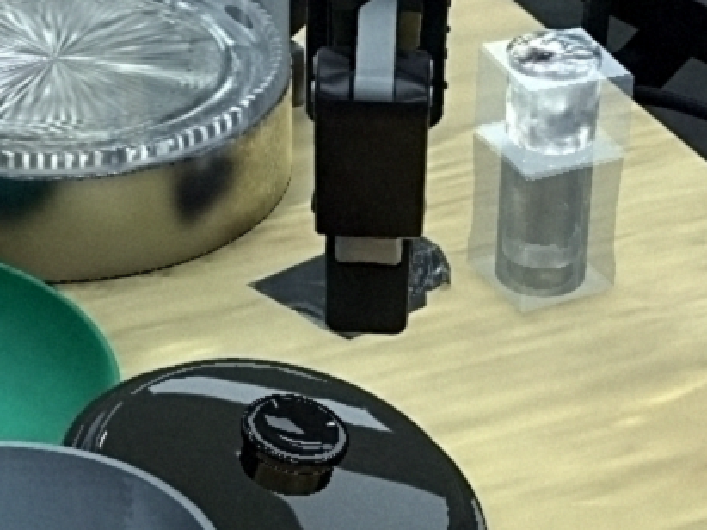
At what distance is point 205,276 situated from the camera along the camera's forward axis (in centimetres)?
95.7

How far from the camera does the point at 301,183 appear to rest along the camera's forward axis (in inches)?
39.79

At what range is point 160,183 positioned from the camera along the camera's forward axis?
0.941 metres

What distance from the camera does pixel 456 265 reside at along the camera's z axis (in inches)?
38.02

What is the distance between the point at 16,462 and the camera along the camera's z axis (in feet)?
2.500

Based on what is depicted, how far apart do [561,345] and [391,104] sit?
0.239 metres

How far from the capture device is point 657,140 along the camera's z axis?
1.043 metres

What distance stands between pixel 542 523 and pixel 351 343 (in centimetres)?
10.9

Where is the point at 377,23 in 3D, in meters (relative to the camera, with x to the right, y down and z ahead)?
(0.006, -0.058, 0.714)

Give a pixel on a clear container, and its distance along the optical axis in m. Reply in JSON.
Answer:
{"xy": [568, 114], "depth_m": 0.909}

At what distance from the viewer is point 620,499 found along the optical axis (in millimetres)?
854

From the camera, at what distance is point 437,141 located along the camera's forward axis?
40.88 inches

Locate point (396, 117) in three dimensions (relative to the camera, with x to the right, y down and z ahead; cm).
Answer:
(1.0, -3.5, 70.3)
